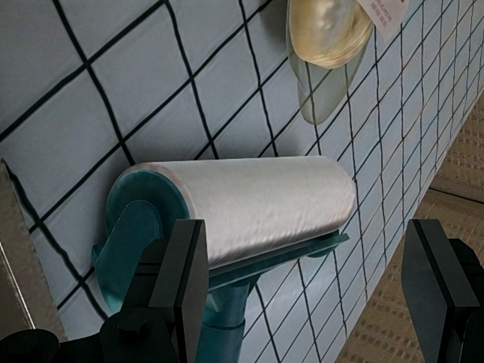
[request] Gripper pointing at the point at <240, 215> with under 2 cm of offset from its axis? (Y/N)
[reply] N
[request] Gripper pointing at the point at <158, 120> with under 3 cm of offset from its axis? (Y/N)
[reply] N
[request] Gripper pointing at the point at <58, 55> with under 5 cm of offset from its axis? (Y/N)
[reply] N
[request] the depth at the point at <240, 215>? Tell me briefly.
[reply] Maybe 24.7 cm.
[request] The point at <58, 55> — depth? Tell me briefly.
[reply] Close to 20.4 cm.
